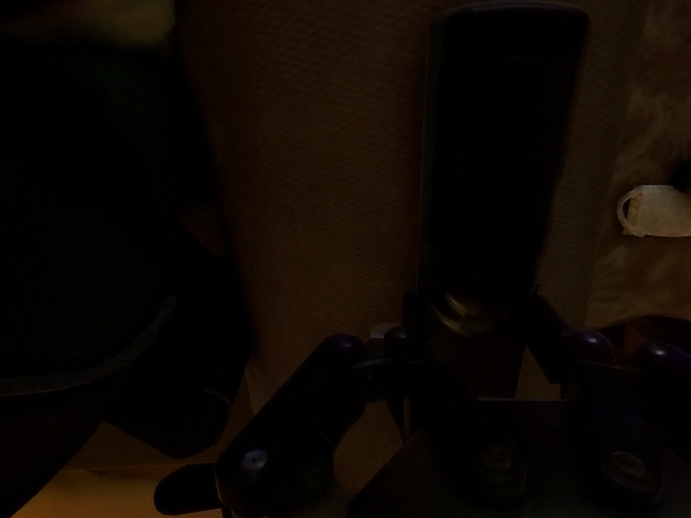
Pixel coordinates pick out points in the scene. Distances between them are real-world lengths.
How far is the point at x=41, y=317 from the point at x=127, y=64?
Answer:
~13.8 centimeters
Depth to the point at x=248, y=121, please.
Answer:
~18.4 centimeters
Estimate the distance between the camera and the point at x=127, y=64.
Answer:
~20.1 centimeters
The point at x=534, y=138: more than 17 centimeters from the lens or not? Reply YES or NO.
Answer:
NO
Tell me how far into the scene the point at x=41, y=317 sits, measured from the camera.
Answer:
~12.7 centimeters
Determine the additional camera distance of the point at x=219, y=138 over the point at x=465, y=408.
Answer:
~13.1 centimeters
